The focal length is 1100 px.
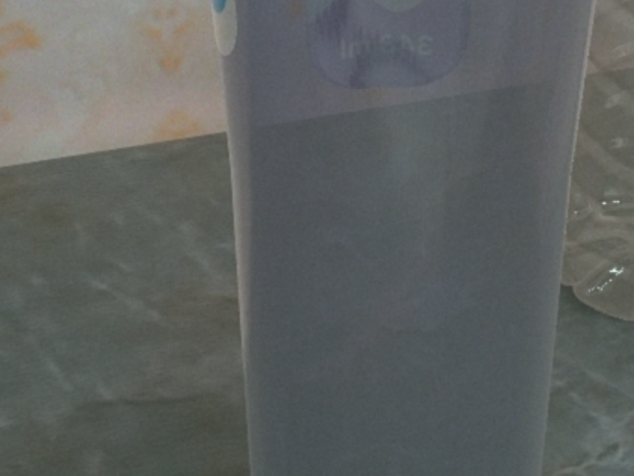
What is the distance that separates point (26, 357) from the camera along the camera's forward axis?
28.6 centimetres

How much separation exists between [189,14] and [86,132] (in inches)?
2.15

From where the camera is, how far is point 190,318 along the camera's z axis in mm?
297

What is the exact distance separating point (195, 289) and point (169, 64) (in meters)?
0.104

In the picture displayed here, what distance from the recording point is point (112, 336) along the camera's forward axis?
0.958ft

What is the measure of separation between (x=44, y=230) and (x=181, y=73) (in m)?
0.081

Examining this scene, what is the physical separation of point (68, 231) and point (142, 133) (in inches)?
2.70

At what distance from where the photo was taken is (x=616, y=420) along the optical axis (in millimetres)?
260

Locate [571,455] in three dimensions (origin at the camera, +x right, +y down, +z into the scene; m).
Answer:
(0.058, 0.050, 0.252)

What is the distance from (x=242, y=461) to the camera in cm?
25.4

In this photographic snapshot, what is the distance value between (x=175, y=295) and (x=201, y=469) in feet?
0.213

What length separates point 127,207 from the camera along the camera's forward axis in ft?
1.121

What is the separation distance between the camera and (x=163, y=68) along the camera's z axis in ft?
1.243

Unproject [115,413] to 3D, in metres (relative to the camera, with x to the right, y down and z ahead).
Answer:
(-0.048, 0.041, 0.268)

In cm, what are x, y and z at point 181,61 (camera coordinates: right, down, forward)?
(-4.6, -6.1, 37.9)

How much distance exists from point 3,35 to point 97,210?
0.069 meters

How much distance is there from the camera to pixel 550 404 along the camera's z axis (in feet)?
0.871

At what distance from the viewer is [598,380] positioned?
272mm
